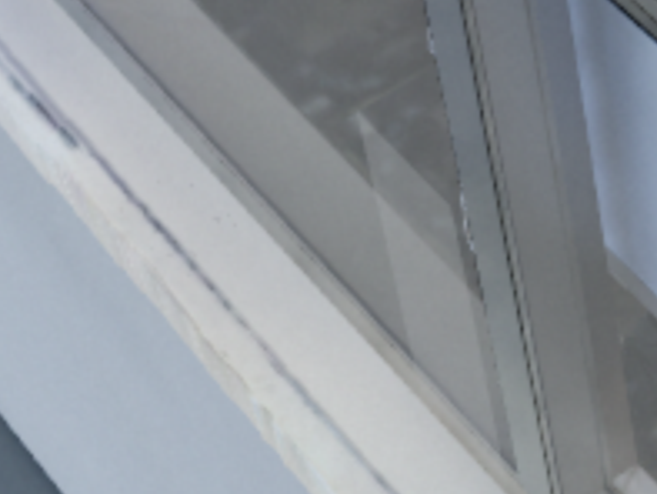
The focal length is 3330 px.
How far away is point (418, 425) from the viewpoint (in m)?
4.69

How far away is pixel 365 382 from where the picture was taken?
15.630 feet

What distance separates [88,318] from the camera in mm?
6409

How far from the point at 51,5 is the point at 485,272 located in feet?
4.75

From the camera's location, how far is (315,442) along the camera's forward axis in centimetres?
473.2

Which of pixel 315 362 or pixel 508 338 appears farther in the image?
pixel 315 362

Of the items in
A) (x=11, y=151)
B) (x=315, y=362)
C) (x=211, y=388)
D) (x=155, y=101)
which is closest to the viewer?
(x=315, y=362)

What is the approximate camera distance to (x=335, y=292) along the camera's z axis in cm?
481.9

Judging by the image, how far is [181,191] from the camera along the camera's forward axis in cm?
507.1

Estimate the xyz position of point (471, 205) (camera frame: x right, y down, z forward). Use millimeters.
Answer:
(175, -51, 4058)

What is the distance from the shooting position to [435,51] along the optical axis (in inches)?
152.75

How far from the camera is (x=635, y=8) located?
3.28 meters

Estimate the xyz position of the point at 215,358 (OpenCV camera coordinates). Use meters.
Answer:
(-0.166, 0.164, 4.890)

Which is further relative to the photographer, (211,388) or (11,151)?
(11,151)

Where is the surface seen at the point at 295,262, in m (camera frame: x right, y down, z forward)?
(-0.049, 0.022, 4.927)

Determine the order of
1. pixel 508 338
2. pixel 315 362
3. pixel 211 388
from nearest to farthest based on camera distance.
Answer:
pixel 508 338
pixel 315 362
pixel 211 388

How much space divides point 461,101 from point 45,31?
1.59 m

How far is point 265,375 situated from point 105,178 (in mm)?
493

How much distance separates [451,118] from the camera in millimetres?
3953

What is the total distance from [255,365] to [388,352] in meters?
0.22

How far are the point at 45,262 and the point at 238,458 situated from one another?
0.80 meters

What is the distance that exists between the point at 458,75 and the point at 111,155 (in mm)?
1396
